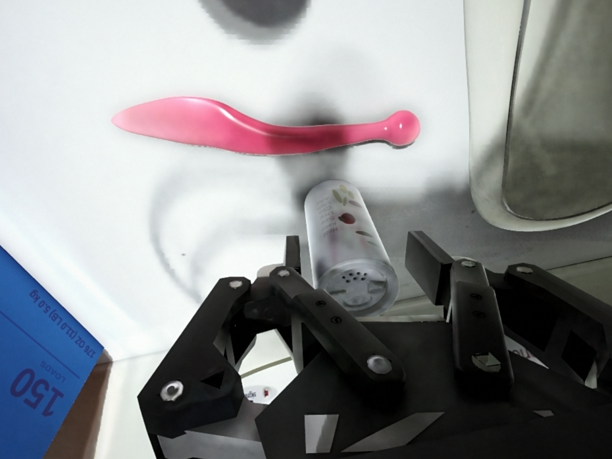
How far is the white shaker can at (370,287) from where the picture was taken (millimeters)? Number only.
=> 155
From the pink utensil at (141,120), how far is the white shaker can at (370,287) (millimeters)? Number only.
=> 162
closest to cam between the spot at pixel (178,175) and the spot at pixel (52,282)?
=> spot at pixel (178,175)
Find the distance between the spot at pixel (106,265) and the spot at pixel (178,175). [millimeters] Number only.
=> 105
